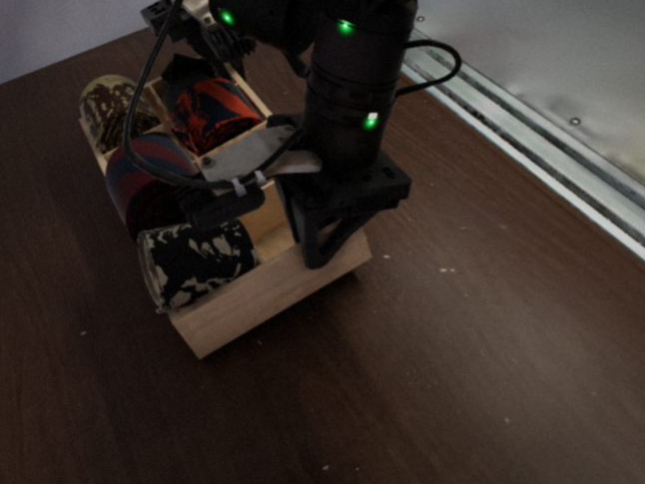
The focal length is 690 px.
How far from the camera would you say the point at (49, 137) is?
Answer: roughly 822 mm
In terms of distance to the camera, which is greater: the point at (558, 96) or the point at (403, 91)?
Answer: the point at (558, 96)
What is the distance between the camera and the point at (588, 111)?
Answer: roughly 677 mm
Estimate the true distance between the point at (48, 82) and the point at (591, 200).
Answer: roughly 699 mm
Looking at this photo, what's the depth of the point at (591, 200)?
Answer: roughly 607 mm
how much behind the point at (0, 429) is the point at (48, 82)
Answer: roughly 385 mm
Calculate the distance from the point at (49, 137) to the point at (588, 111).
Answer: roughly 602 mm
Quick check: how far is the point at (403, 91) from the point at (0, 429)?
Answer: roughly 398 mm
